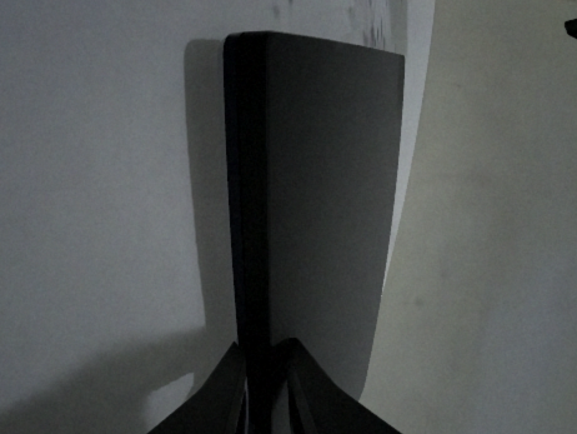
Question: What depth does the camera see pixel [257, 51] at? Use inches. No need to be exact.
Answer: 3

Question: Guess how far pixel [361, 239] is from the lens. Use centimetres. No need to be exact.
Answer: 18

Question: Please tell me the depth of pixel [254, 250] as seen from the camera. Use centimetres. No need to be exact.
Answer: 8

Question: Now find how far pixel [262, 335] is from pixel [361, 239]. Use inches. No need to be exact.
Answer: 4

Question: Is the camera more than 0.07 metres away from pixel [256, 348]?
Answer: Yes.

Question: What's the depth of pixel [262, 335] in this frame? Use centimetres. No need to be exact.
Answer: 9

